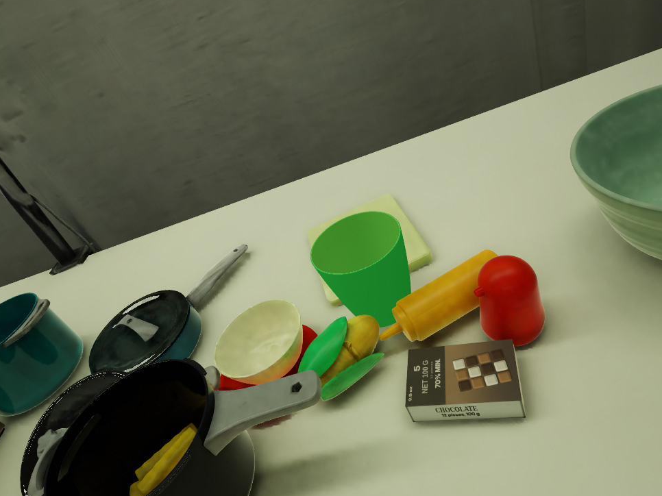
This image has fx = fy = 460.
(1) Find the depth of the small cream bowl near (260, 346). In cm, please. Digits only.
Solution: 42
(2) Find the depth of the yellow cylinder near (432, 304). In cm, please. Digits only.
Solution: 35
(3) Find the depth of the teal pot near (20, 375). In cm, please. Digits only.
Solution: 47
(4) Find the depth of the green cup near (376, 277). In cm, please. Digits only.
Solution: 34
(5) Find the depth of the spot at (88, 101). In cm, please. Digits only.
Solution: 85
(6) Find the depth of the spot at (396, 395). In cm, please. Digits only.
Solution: 34
